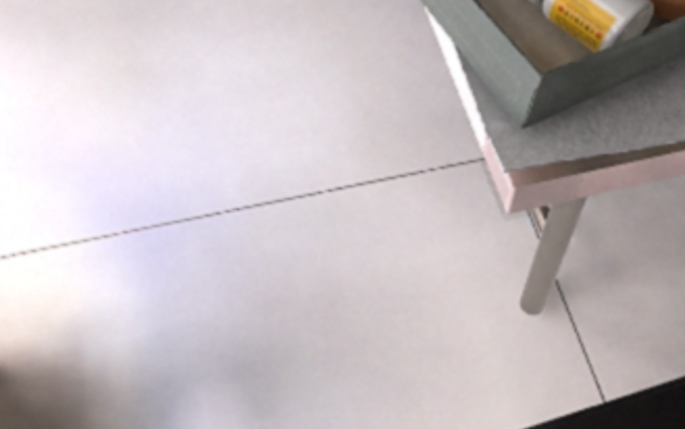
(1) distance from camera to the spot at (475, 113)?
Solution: 43.7cm
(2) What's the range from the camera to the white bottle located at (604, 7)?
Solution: 40.2cm
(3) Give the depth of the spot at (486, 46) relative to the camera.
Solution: 41.1cm
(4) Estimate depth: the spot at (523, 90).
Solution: 39.6cm
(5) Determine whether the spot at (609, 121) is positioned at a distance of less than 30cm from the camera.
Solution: no
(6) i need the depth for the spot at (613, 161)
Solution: 40.6cm
